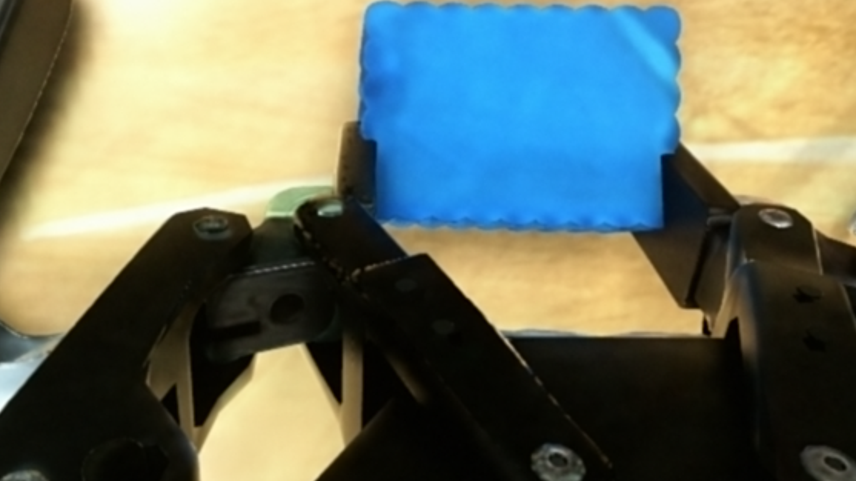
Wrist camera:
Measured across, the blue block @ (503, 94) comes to 63mm.
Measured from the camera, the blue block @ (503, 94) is 142mm away.
